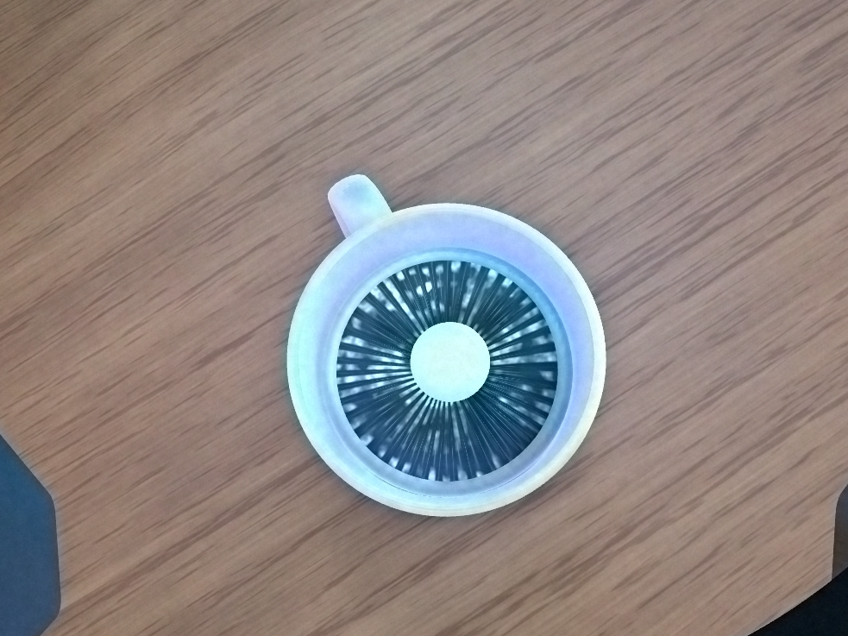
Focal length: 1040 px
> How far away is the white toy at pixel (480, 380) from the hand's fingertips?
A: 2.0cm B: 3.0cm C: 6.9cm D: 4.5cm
C
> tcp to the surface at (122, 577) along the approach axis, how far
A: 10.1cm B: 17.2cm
A
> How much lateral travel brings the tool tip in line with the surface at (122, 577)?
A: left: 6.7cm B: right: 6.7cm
A
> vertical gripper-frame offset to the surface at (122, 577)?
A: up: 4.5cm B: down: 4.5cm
B
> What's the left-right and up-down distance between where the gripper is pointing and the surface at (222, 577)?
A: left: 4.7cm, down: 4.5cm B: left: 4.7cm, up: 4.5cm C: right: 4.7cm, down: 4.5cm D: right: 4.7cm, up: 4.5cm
A
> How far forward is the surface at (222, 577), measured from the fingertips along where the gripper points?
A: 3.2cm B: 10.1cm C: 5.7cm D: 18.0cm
B
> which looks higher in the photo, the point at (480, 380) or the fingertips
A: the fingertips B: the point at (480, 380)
B
